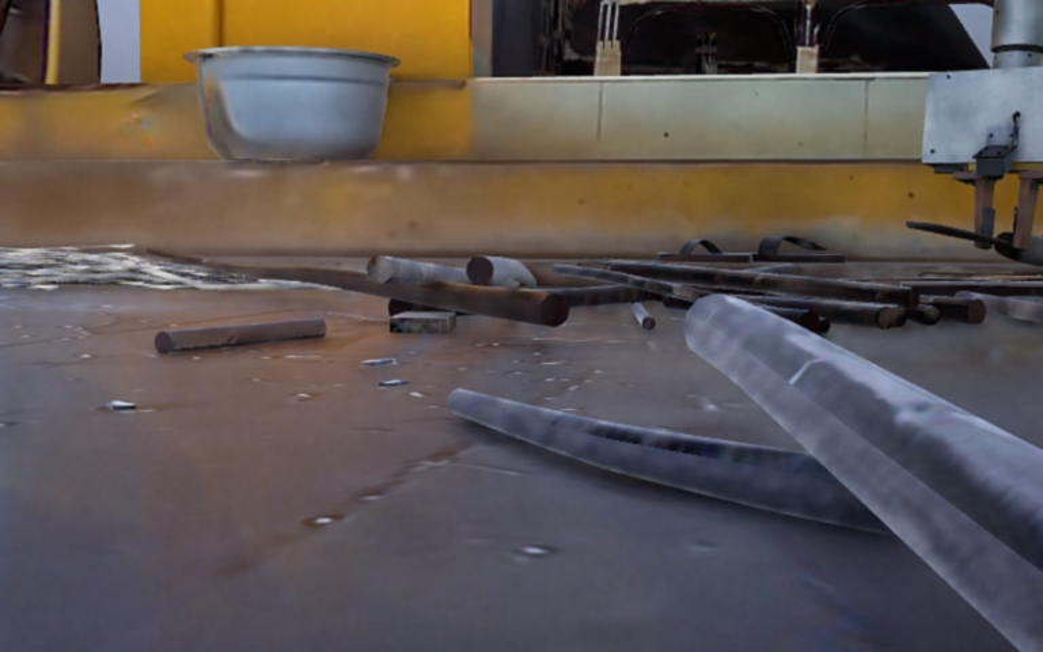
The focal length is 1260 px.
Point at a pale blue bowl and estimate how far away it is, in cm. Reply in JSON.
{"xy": [275, 90], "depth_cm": 262.4}
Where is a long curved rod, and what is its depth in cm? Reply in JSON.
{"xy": [672, 462], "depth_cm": 40.9}
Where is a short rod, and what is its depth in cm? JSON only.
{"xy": [196, 340], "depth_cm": 91.7}
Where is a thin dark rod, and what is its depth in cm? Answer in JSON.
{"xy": [552, 317], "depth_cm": 99.3}
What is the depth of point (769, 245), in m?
2.437
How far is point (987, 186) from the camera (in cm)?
112.9
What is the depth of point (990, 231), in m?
1.134
